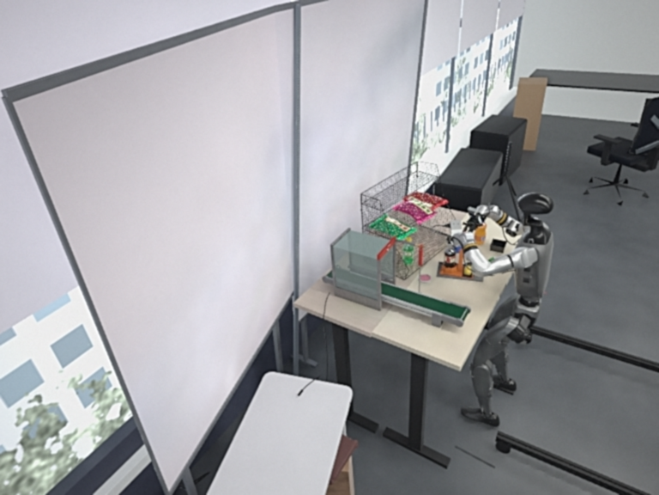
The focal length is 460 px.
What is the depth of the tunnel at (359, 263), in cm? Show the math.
True span ≈ 33.9 cm
Edges: (330, 254), (396, 276)
Span in the image = sqrt((396 - 330)^2 + (276 - 254)^2) = 70 px
Depth = focal length * true span / span in the image = 460 * 33.9 / 70 = 222.8 cm
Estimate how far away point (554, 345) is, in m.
2.928
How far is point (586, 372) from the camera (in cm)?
273.6
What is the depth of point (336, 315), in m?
2.139
